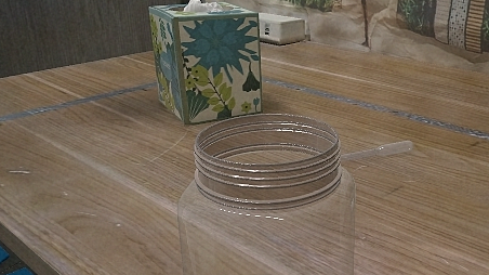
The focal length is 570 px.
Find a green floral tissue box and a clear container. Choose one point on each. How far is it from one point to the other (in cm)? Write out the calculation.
Green floral tissue box: pixel (194, 73), depth ≈ 69.4 cm
Clear container: pixel (238, 197), depth ≈ 29.0 cm
Gap across the image ≈ 16.2 cm
Depth gap = 69.4 - 29.0 = 40.4 cm
Distance = sqrt(gap across the image^2 + depth gap^2) = sqrt(16.2^2 + 40.4^2) = 43.5 cm
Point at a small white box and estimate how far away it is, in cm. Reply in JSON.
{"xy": [269, 33], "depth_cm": 116.1}
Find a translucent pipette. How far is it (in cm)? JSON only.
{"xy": [386, 147], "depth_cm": 61.8}
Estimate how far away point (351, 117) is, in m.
0.74
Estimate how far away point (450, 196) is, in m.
0.53
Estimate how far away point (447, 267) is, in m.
0.42
